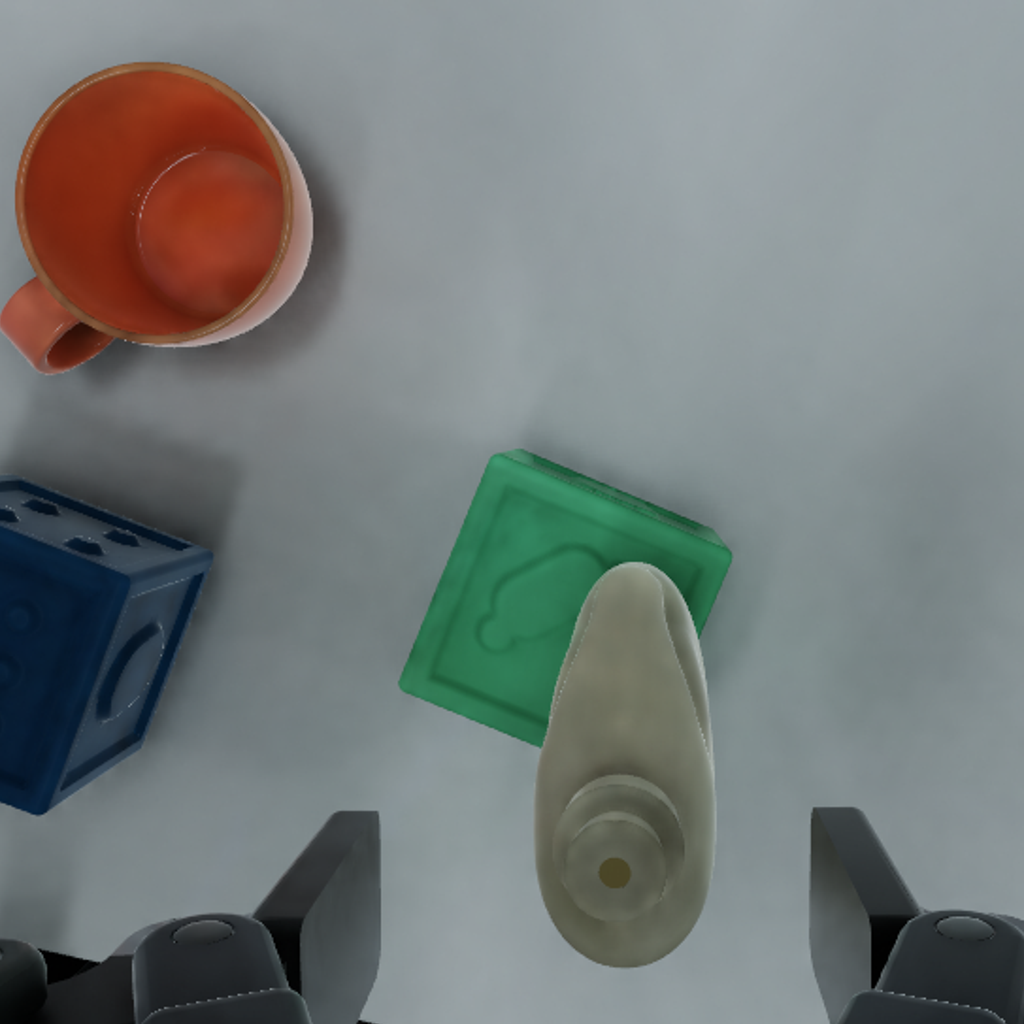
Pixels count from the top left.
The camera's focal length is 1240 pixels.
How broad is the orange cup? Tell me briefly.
60 millimetres or so.

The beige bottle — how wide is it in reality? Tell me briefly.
Just about 26 millimetres.

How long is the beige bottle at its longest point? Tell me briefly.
Best guess, 63 millimetres.

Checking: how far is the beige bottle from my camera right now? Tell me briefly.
171 millimetres from the camera.

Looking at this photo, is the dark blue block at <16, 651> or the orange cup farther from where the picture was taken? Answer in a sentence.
That would be the orange cup.

